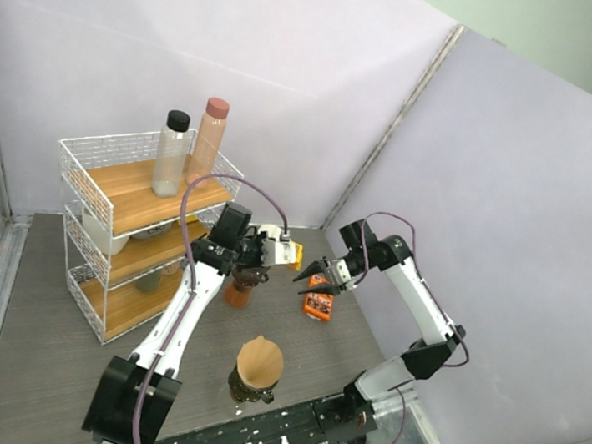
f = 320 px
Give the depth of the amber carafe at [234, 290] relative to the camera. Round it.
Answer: 40 in
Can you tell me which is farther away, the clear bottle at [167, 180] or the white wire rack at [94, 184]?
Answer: the clear bottle
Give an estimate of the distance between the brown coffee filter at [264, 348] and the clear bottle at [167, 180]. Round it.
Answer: 17 in
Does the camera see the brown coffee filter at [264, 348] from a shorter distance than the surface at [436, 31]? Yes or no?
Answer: yes
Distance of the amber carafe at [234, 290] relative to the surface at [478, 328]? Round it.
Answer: 29 in
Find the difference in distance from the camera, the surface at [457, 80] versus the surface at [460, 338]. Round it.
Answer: 14 in
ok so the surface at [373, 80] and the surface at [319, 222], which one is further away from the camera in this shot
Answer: the surface at [319, 222]
